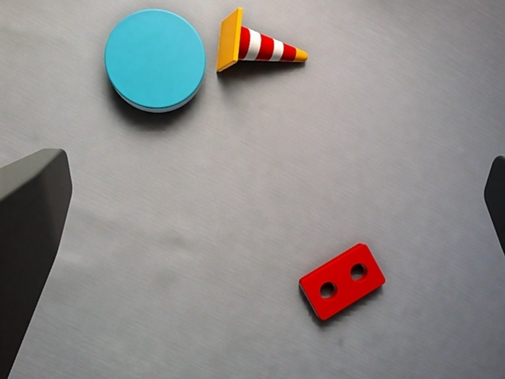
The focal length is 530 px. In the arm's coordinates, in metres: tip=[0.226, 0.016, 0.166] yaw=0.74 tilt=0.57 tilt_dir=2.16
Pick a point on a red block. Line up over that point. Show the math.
Red block: at (349, 289)
Where the gripper would land: (217, 187)
Error right in the image: about 0.073 m
Error up in the image: about -0.056 m
Image right, in the arm's axes = (cos(yaw), sin(yaw)) = (cos(0.74), sin(0.74)) = (0.738, 0.674)
Image up, in the arm's axes = (-sin(yaw), cos(yaw)) = (-0.674, 0.738)
Move = error right * image right + error up * image up = 0.073 * (0.738, 0.674) + (-0.056) * (-0.674, 0.738) = (0.092, 0.008) m
Goal = tip + move = (0.226, 0.016) + (0.092, 0.008) = (0.318, 0.024) m
Distance to move = sqrt(0.092^2 + 0.008^2) = 0.092 m
Lined up before the move (within 0.02 m)? 0.092 >= 0.02, so no
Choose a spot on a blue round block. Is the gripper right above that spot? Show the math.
Blue round block: at (152, 81)
Where the gripper would land: (217, 187)
Error right in the image: about -0.035 m
Error up in the image: about 0.054 m
Image right, in the arm's axes = (cos(yaw), sin(yaw)) = (cos(0.74), sin(0.74)) = (0.738, 0.674)
Image up, in the arm's axes = (-sin(yaw), cos(yaw)) = (-0.674, 0.738)
Move = error right * image right + error up * image up = -0.035 * (0.738, 0.674) + 0.054 * (-0.674, 0.738) = (-0.062, 0.016) m
Goal = tip + move = (0.226, 0.016) + (-0.062, 0.016) = (0.164, 0.032) m
Distance to move = sqrt((-0.062)^2 + 0.016^2) = 0.064 m
Lined up (within 0.02 m)? 0.064 >= 0.02, so no
